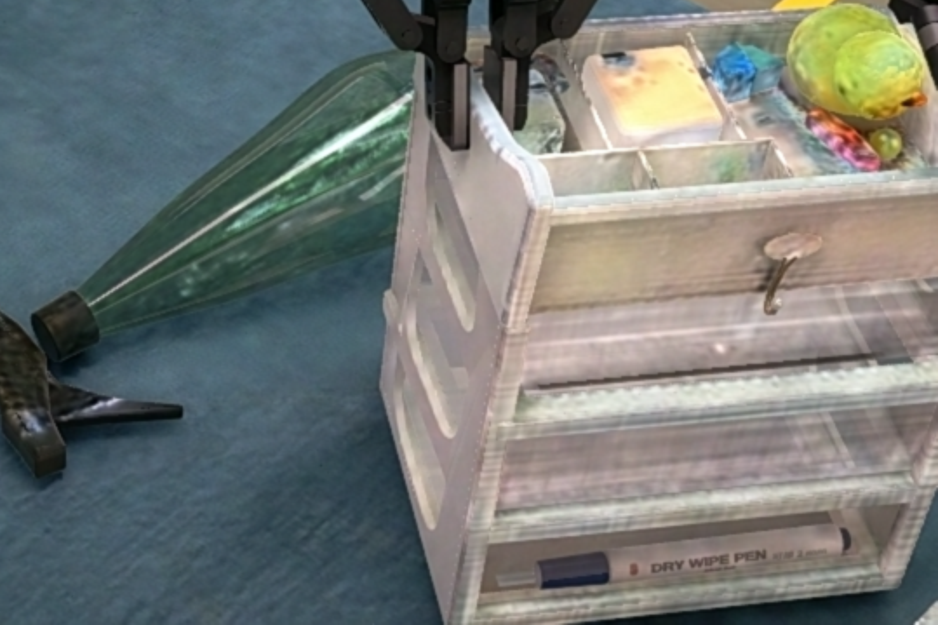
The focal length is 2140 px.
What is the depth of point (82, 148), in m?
1.19
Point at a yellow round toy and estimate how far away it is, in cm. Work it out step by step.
Location: (881, 68)
Edges: (787, 61), (922, 61)
Span in pixels = 922 - 787 = 135 px
True span ≈ 5.9 cm
Depth = focal length * true span / span in pixels = 2140 * 5.9 / 135 = 93.5 cm
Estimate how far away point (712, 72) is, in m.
0.94
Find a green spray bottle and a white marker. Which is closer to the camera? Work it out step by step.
Green spray bottle: pixel (340, 138), depth ≈ 108.1 cm
White marker: pixel (568, 582), depth ≈ 93.4 cm
Compare the depths: 93.4 < 108.1
Answer: white marker
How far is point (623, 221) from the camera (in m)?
0.81
